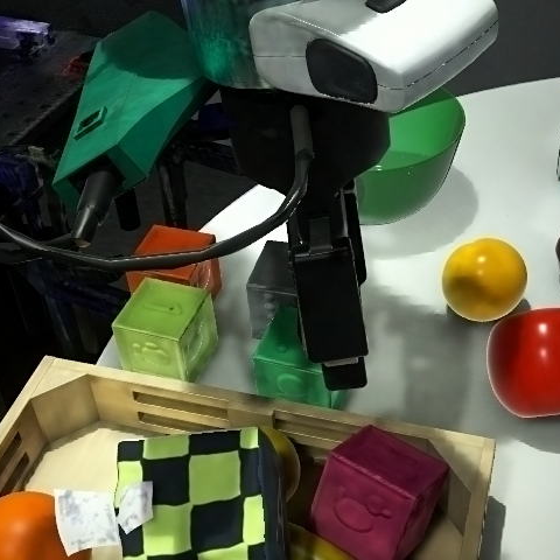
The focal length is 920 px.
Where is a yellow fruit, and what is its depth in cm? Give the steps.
Position in the image: (491, 284)
Edge pixels: (445, 299), (523, 260)
Size in the image = √((523 − 445)² + (299 − 260)²) = 87 px
Real size ≈ 6.2 cm
Distance from the camera = focal length × real size / size in the image = 920 × 6.2 / 87 = 65.6 cm
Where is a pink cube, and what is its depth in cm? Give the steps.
Position in the image: (389, 503)
Edge pixels: (351, 556), (398, 438)
Size in the image = √((398 − 351)² + (556 − 438)²) = 127 px
Real size ≈ 7.5 cm
Distance from the camera = focal length × real size / size in the image = 920 × 7.5 / 127 = 54.3 cm
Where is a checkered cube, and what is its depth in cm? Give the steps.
Position in the image: (211, 473)
Edge pixels: (53, 493), (285, 493)
Size in the image = 285 − 53 = 232 px
Real size ≈ 12.1 cm
Distance from the camera = focal length × real size / size in the image = 920 × 12.1 / 232 = 48.0 cm
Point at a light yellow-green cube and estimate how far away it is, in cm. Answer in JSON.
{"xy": [177, 348], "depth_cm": 63.6}
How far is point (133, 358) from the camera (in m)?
0.670
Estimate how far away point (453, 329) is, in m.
0.689
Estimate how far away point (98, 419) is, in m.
0.645
